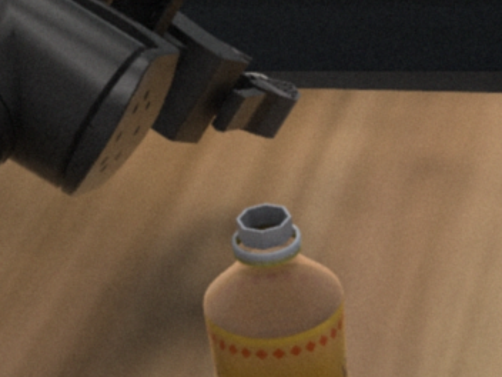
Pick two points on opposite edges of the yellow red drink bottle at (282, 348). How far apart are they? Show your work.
True size ≈ 6.3 cm
Edges: (212, 356), (344, 342)
Size in pixels = √((344 - 212)² + (356 - 342)²) = 133 px
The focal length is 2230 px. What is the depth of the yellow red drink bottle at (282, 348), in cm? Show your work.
Depth = focal length × true size / size in pixels = 2230 × 6.3 / 133 = 105.6 cm
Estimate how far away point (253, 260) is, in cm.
103.0
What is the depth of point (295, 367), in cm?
103.8
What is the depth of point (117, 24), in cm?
107.2
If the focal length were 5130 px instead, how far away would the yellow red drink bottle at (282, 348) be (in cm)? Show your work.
Depth = focal length × true size / size in pixels = 5130 × 6.3 / 133 = 243.0 cm
